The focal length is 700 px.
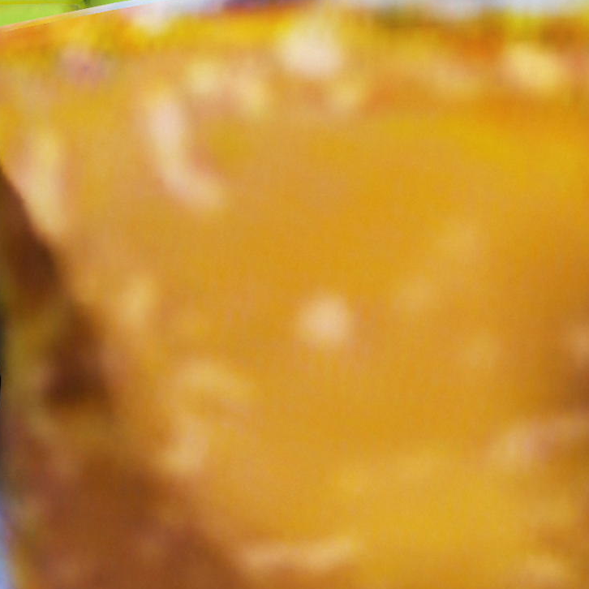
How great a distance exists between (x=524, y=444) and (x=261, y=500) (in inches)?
1.03

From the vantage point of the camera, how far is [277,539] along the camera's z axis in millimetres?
71

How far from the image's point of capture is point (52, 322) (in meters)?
0.069

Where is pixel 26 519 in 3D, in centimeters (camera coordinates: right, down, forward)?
(-2.9, 2.4, 7.5)

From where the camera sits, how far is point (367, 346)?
0.065m

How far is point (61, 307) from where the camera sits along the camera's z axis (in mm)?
69

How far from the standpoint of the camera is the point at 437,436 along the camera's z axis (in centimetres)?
6.6

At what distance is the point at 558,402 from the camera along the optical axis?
64mm

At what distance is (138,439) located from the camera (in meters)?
0.070

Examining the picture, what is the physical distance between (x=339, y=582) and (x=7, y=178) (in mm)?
52

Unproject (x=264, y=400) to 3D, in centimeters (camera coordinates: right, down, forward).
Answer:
(-0.3, 1.0, 6.7)

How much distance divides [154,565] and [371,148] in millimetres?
49

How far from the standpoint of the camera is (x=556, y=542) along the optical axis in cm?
6.8

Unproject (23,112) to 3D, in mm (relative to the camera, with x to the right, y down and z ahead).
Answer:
(-26, -17, 66)

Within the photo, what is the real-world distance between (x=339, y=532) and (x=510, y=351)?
2.5cm

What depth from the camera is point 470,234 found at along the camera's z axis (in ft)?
0.201

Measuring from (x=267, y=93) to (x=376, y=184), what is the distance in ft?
0.041
